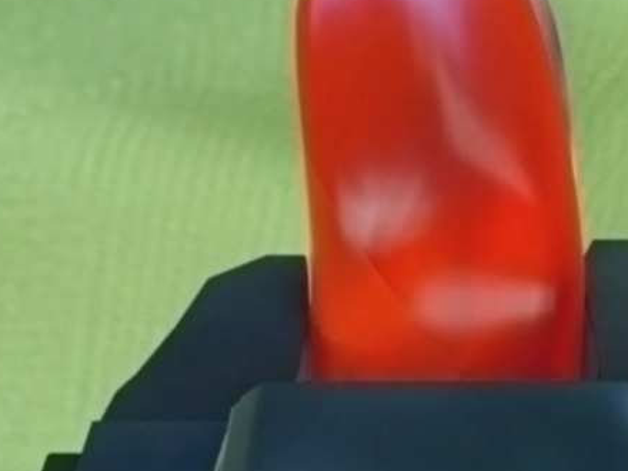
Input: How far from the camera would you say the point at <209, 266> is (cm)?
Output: 22.2
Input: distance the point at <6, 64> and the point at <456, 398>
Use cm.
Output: 12.2
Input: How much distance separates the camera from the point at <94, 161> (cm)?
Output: 21.4
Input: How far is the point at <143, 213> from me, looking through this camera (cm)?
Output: 21.8
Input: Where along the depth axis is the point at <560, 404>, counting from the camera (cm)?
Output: 9.8
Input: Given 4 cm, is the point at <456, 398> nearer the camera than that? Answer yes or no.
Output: no
